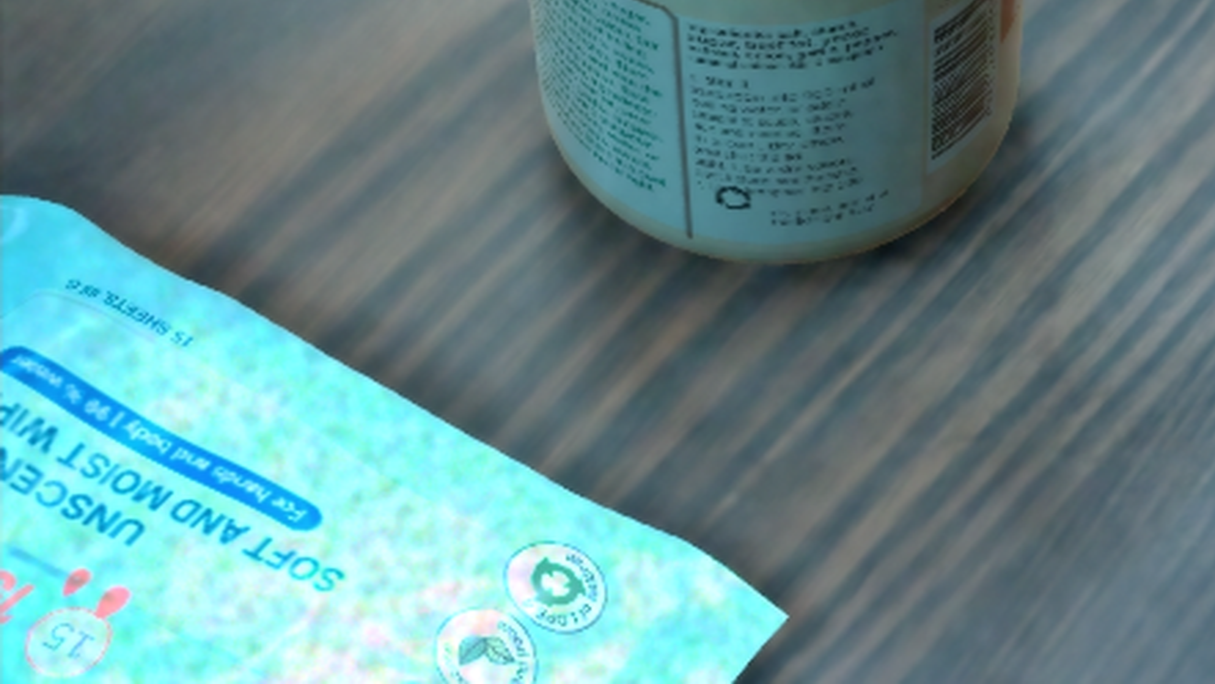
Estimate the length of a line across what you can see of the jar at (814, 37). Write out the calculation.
Physical span ≈ 6.4 cm
Edge pixels: (536, 46), (1022, 31)
Span in the image = √((1022 − 536)² + (46 − 31)²) = 486 px
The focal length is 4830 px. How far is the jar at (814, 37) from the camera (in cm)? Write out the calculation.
Distance from the camera = focal length × physical span / span in the image = 4830 × 6.4 / 486 = 63.6 cm
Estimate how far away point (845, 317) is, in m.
0.642
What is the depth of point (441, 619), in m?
0.584
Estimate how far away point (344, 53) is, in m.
0.674
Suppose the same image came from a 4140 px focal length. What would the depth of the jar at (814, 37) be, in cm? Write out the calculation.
Distance from the camera = focal length × physical span / span in the image = 4140 × 6.4 / 486 = 54.5 cm
